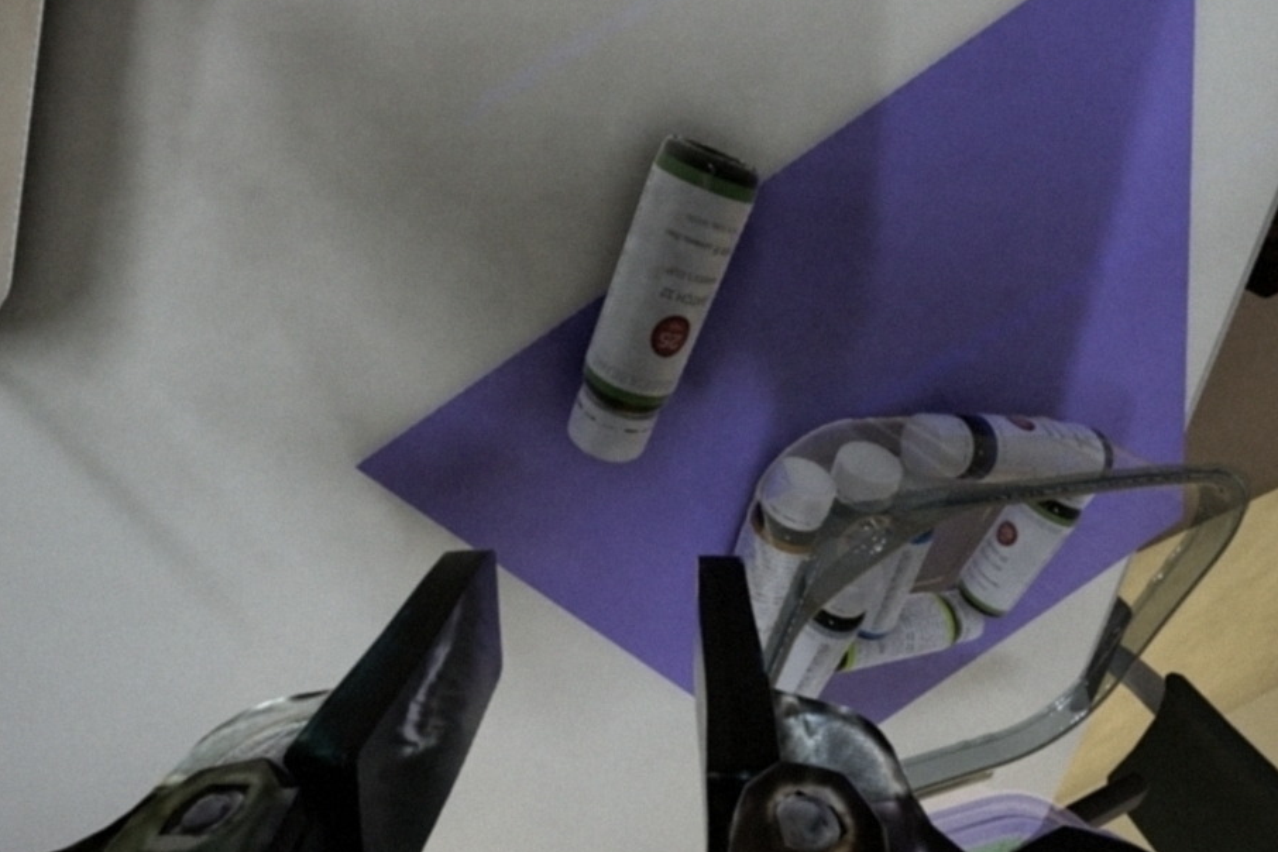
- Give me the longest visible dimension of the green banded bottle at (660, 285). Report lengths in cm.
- 7.9 cm
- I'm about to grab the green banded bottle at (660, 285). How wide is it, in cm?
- 2.3 cm
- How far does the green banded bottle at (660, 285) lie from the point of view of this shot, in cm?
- 13.0 cm
